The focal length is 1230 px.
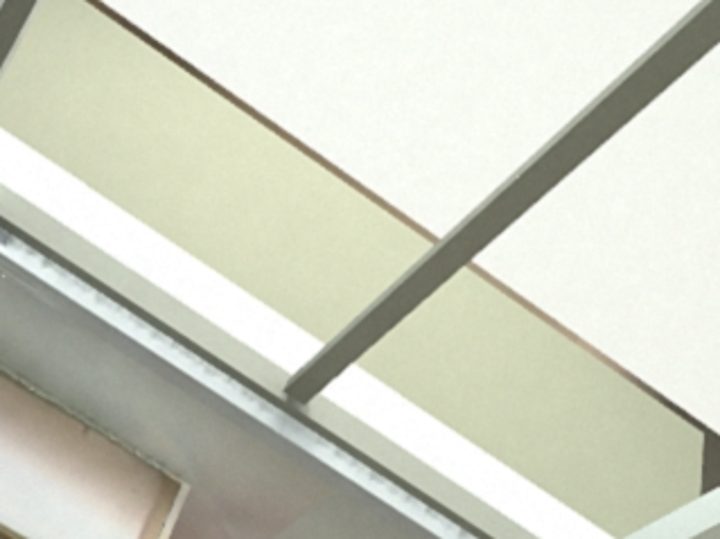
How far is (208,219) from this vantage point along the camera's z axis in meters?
2.185

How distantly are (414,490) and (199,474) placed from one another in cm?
34.5

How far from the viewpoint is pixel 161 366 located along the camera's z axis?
179.3 cm

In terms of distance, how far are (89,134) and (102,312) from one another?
0.493 meters

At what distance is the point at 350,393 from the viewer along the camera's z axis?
1.953 meters

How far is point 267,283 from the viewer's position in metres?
2.182

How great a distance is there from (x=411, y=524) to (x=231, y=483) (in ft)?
0.970

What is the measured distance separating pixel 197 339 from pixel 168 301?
0.073 metres

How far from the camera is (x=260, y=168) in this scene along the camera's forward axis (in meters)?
2.343

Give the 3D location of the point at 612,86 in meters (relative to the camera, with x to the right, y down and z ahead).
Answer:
(0.278, -0.202, 1.399)

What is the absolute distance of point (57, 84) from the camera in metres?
2.156

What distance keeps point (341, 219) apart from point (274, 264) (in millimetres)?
231

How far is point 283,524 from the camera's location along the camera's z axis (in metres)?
1.985

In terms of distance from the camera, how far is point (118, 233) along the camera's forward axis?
1.858m

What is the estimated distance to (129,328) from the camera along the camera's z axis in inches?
69.60

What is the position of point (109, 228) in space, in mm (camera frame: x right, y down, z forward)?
(-383, -62, 1853)

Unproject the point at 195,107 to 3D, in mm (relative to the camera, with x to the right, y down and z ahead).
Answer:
(-315, -310, 2333)
